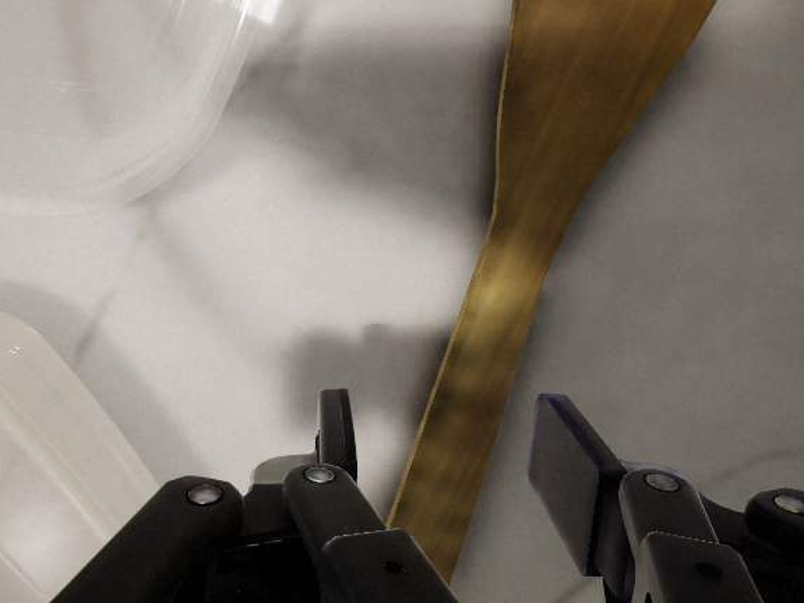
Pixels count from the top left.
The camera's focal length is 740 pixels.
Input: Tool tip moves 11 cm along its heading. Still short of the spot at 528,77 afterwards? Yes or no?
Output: no
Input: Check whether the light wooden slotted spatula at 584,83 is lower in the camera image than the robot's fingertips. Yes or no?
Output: No.
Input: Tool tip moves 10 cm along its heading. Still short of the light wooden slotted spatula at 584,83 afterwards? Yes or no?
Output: no
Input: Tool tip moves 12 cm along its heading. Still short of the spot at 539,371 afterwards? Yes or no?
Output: no
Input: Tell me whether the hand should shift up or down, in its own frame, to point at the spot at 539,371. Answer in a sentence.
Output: To aim directly at the spot at 539,371, the end effector must shift, in its own frame, down.
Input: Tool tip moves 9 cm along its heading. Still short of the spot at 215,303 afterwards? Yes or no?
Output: no
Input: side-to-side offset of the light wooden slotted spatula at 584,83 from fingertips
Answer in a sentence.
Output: Taken left-right from the claw, the light wooden slotted spatula at 584,83 is located 1.8 in to the right.
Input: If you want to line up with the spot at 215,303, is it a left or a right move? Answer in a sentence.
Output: In the photo, the spot at 215,303 is found to the left of the gripper.
